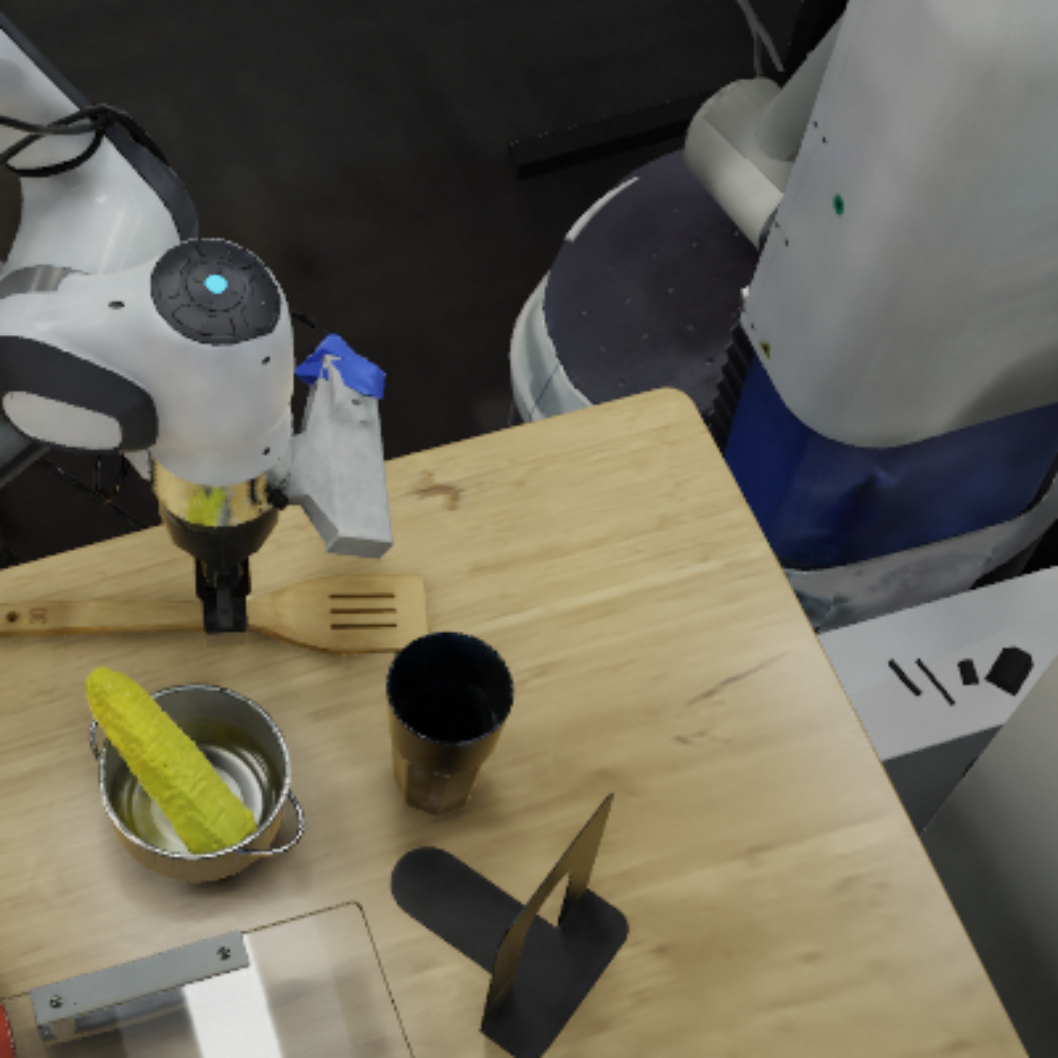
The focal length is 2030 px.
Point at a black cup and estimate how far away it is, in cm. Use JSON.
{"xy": [432, 702], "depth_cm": 130.2}
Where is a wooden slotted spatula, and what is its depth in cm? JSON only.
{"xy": [321, 601], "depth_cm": 139.8}
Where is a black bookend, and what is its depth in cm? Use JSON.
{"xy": [488, 932], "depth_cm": 127.9}
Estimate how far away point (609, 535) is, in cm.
144.1
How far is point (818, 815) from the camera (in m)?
1.330
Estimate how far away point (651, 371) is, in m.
2.104
